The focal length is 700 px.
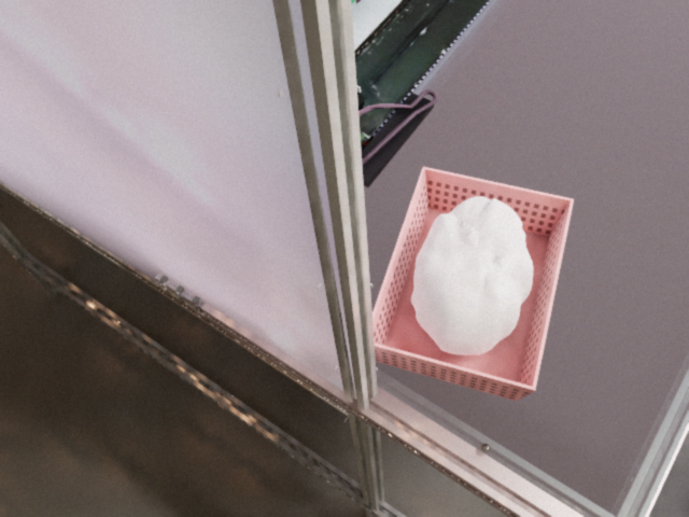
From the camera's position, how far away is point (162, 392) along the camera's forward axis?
172.1 centimetres

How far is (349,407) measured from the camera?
0.879 m

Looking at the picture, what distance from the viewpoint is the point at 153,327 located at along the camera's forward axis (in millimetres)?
1820

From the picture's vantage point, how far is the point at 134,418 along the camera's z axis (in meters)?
1.691

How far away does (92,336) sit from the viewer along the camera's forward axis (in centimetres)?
182.1

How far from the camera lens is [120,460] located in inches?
64.49

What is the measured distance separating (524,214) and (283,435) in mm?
757

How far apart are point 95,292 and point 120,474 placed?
517mm

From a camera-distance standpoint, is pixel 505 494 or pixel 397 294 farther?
pixel 397 294

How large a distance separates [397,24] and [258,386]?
0.931 m

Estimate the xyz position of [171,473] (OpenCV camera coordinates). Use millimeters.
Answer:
(-401, 498, 1612)

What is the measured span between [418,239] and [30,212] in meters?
1.511

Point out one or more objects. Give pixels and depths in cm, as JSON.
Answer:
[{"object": "white bag", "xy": [488, 274], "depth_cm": 79.5}]

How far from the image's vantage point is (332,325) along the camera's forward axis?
0.685m

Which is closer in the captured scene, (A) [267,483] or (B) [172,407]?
(A) [267,483]

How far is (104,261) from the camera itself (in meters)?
1.945

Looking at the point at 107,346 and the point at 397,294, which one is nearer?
the point at 397,294

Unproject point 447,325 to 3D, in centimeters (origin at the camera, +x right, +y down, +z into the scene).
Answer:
(11.8, 7.7, 79.8)
